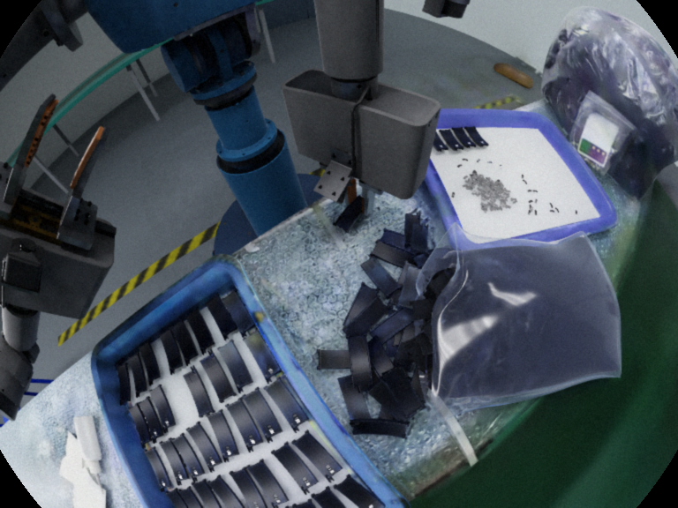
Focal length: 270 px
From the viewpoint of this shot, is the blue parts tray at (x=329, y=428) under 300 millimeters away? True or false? True
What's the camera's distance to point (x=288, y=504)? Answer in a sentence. The depth is 187 millimeters.
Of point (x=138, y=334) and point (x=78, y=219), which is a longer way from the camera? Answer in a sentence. Point (x=138, y=334) is the more distant one.
